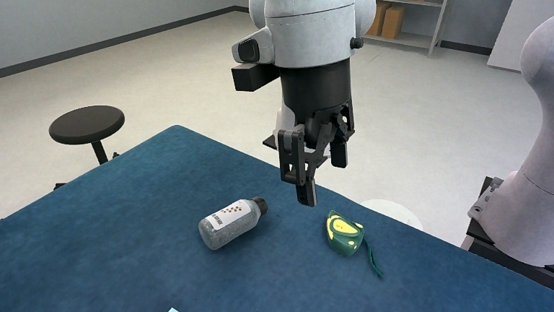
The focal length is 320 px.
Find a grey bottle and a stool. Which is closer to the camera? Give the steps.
Grey bottle: at (211, 226), depth ≈ 54.6 cm
Stool: at (94, 127), depth ≈ 143.4 cm
Compare the depths: 54.6 < 143.4
Closer to the camera: grey bottle
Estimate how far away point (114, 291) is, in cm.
51.1
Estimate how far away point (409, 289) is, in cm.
51.6
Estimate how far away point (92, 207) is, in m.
0.658
